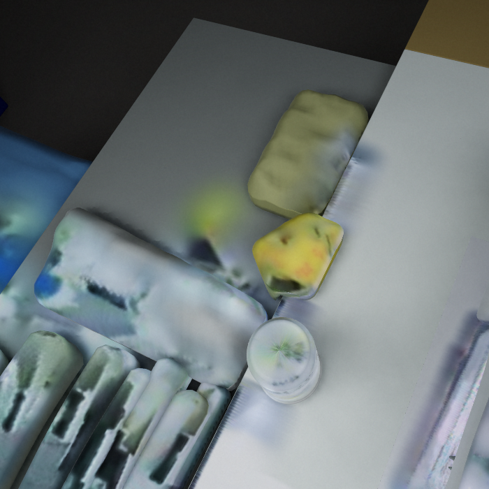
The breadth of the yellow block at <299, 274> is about 12.4 centimeters.
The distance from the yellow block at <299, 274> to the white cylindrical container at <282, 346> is 17.3 centimeters.
